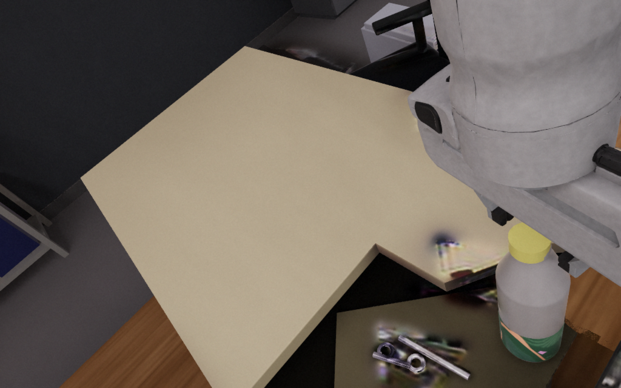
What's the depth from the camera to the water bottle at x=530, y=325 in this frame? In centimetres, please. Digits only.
38.9
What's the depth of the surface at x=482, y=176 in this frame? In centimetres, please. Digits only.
25.4
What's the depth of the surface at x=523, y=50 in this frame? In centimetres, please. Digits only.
17.4
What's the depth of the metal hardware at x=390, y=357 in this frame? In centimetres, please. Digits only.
51.6
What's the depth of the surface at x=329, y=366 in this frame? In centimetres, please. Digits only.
55.8
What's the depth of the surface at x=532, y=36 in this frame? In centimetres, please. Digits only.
16.8
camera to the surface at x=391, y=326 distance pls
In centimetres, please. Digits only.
55.2
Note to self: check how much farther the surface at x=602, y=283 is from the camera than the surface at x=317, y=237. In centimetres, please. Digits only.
47.2
